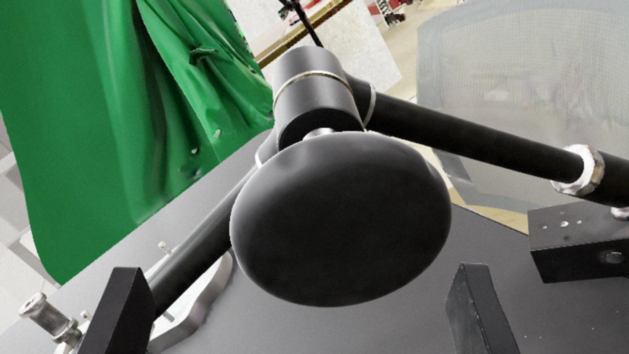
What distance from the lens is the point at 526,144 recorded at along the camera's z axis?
24.6 centimetres

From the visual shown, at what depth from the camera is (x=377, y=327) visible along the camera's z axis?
0.376 m

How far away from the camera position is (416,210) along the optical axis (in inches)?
5.09

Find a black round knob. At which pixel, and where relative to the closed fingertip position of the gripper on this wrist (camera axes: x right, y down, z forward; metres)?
(339, 184), offset (0.010, -0.020, -0.015)

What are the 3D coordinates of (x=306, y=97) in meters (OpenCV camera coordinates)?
(-0.003, -0.032, 0.176)

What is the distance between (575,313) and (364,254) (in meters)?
0.235

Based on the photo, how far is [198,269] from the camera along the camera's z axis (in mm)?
225

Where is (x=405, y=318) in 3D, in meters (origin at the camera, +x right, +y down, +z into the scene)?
(0.076, 0.118, 0.368)

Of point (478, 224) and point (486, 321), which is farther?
point (478, 224)

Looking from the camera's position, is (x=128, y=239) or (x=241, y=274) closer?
(x=241, y=274)

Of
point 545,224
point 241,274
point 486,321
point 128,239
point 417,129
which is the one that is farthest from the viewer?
point 128,239

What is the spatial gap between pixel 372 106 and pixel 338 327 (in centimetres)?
25.6

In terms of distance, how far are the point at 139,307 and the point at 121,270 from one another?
11 mm

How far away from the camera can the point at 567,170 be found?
0.257 meters

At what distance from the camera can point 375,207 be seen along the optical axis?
12.6 centimetres

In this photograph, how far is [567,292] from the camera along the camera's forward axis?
31.1 cm

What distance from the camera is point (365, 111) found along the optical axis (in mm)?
209

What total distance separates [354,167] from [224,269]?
18.89 inches
